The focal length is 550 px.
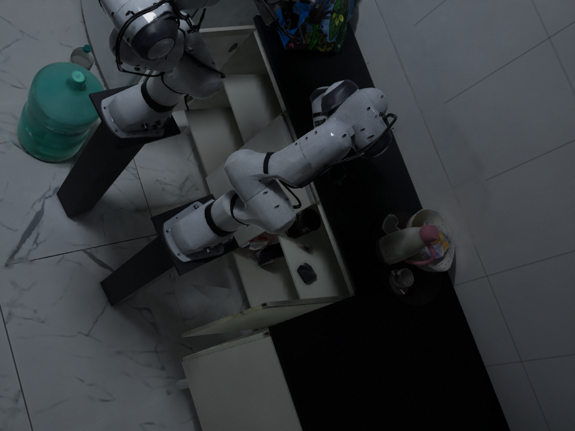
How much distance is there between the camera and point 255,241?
2.481 metres

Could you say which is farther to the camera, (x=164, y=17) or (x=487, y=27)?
(x=487, y=27)

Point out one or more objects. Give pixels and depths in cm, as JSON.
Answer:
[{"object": "green water jug", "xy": [71, 119], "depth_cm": 211.7}, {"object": "white thermos jug", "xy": [399, 246], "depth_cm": 191.4}, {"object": "dark packet", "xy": [276, 252], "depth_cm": 248.0}]

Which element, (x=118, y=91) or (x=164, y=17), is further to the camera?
(x=118, y=91)

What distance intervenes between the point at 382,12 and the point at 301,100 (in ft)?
1.780

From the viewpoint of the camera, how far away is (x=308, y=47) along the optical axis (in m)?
2.139

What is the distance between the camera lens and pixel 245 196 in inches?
58.53

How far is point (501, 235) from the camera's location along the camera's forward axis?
2.002 m

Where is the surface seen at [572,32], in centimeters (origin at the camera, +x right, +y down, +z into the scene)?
(87.4, -56.2, 169.7)

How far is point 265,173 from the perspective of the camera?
144.0cm

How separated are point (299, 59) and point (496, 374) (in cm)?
142.6

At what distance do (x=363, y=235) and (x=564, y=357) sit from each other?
801 millimetres

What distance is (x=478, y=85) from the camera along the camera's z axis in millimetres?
1968

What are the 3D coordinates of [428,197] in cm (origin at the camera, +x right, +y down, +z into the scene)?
(56.5, -7.3, 222.3)

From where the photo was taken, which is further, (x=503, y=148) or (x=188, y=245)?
(x=503, y=148)

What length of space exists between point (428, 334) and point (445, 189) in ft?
1.842

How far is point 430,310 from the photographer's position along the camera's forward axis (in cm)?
208.5

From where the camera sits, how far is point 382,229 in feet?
6.822
